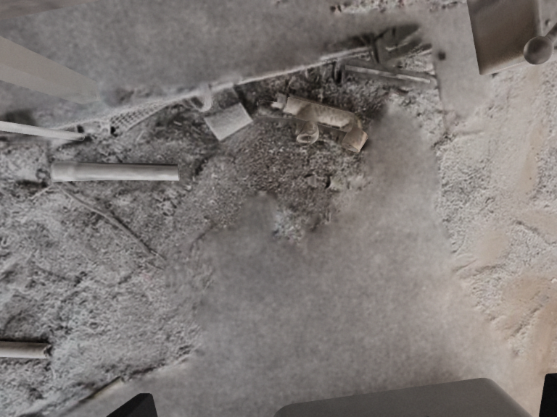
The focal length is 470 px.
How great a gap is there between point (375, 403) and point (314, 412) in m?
0.122

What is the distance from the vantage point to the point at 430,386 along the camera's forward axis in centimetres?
95.4

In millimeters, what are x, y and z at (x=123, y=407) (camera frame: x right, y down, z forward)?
(-33, 43, 102)

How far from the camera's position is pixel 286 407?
0.940m

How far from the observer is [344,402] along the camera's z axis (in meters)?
0.933

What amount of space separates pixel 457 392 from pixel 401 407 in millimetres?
128

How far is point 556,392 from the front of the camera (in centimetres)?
9.4

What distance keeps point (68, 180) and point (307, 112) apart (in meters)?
0.464

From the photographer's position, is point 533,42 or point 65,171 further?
point 65,171

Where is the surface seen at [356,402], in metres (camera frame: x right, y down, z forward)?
(0.156, 0.387, 0.928)

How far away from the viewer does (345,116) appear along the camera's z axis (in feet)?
2.959

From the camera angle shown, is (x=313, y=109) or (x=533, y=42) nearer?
(x=533, y=42)

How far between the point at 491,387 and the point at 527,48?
2.547 feet

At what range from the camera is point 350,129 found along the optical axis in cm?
91.4

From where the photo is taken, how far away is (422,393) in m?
0.933

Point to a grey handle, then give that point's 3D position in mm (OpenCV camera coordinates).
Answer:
(537,45), at (211, -133, 368)

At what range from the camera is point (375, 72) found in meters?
0.927
